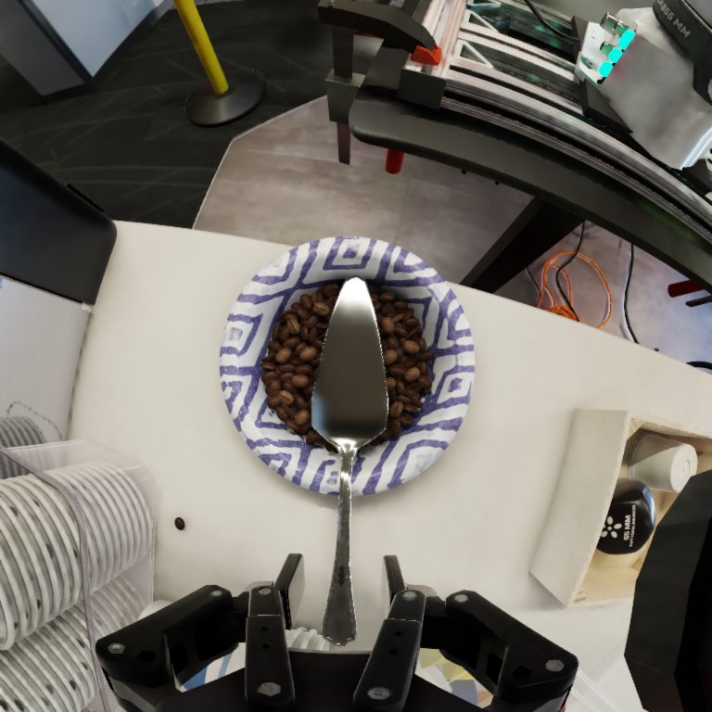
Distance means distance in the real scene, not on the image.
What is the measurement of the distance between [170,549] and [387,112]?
1.339 ft

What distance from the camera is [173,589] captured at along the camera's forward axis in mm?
223

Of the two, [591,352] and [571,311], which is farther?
[571,311]

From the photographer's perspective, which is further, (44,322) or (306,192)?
(306,192)

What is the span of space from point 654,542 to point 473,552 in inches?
10.23

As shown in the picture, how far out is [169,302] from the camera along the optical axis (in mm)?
245

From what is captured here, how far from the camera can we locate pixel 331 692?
6.2 centimetres

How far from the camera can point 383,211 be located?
45.31 inches

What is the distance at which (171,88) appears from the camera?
4.045 ft

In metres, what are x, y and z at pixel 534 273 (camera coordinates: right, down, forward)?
(0.625, -0.291, 1.129)

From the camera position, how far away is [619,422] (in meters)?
0.177

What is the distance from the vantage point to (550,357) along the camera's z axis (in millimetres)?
240

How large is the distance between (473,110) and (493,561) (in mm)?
374

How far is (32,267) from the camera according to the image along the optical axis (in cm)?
16.8

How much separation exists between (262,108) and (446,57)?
1.319m

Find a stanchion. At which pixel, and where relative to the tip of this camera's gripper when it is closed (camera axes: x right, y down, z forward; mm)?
(218,99), offset (-568, -1177, 1003)

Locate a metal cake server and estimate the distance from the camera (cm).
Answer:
(340, 417), 20.9 cm

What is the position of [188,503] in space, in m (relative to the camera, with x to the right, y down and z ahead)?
(-0.124, 0.109, 0.230)

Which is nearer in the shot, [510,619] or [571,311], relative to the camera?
[510,619]
